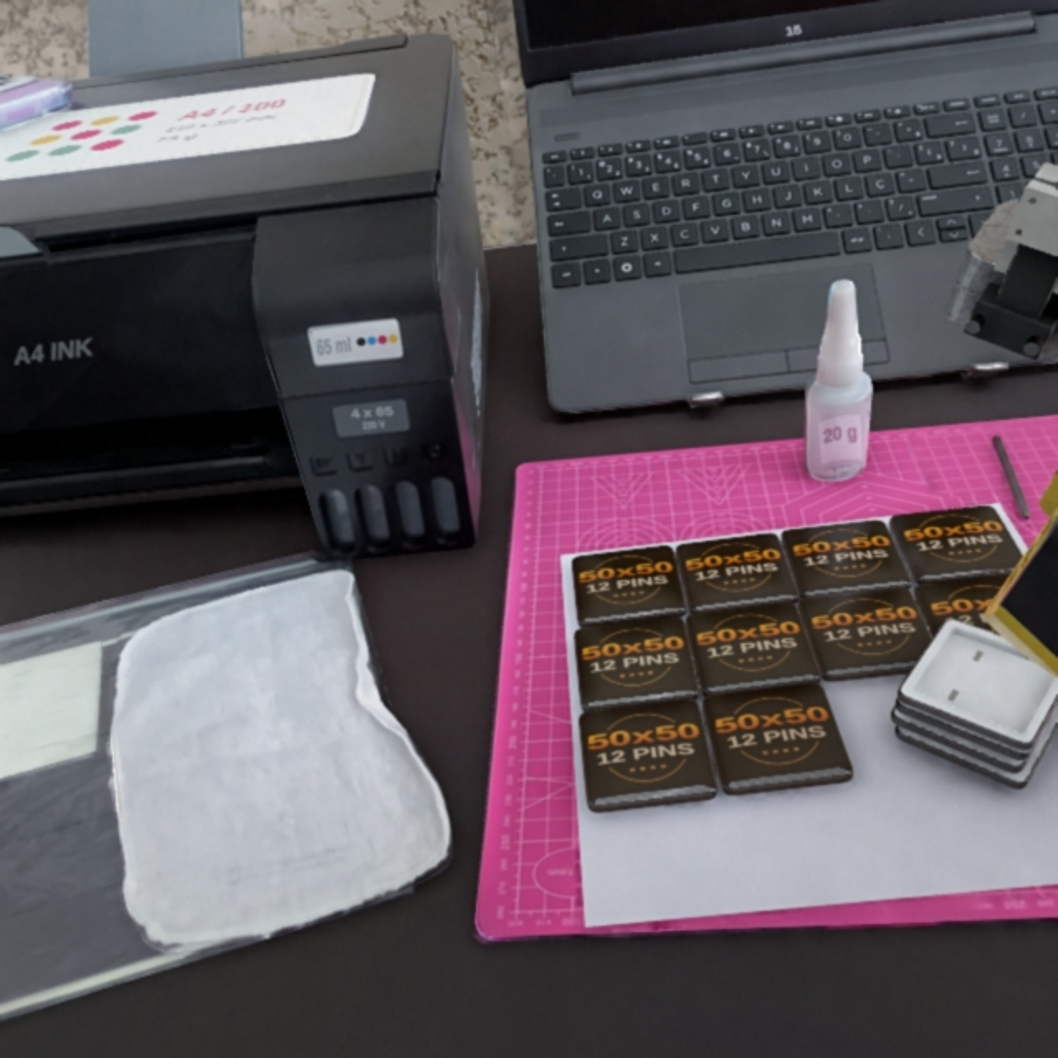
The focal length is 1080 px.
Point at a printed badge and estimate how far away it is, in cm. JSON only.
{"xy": [766, 574], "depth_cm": 50.2}
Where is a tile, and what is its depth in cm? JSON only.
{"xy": [759, 731], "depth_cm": 42.8}
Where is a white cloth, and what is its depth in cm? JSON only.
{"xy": [202, 733], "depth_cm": 47.6}
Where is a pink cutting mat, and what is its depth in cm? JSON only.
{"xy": [898, 468], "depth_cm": 56.7}
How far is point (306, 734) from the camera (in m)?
0.464
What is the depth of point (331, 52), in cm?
70.7
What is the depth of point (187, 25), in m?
0.762
